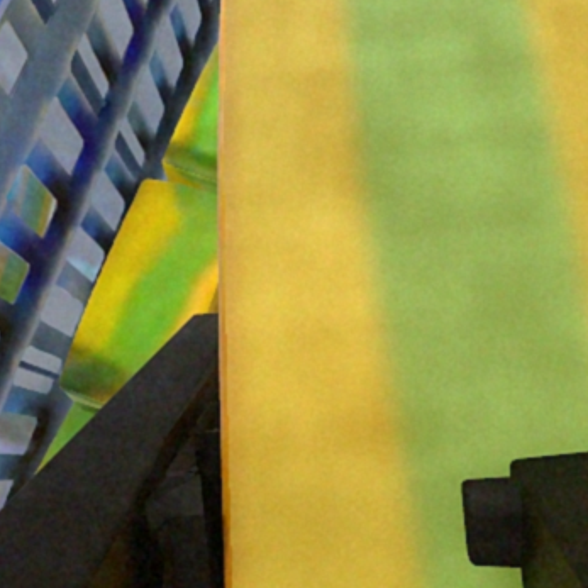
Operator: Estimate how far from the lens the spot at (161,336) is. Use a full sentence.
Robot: The distance between the camera and the spot at (161,336) comes out to 17 centimetres.
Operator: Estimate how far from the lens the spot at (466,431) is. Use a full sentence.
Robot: The distance between the camera and the spot at (466,431) comes out to 4 centimetres.
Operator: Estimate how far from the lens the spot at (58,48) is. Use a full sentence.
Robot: The distance between the camera and the spot at (58,48) comes out to 19 centimetres.
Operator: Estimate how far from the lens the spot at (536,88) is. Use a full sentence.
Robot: The distance between the camera and the spot at (536,88) comes out to 4 centimetres.
